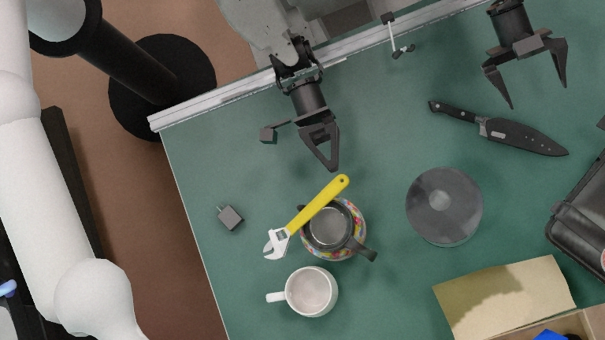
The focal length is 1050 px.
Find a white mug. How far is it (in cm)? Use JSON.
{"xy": [317, 286], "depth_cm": 194.8}
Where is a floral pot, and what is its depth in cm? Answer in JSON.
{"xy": [331, 238], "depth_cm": 195.3}
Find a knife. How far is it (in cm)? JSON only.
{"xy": [491, 127], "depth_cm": 193.2}
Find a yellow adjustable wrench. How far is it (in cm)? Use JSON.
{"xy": [278, 244], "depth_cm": 183.3}
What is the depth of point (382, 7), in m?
2.52
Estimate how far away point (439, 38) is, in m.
1.98
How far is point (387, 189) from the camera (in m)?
1.96
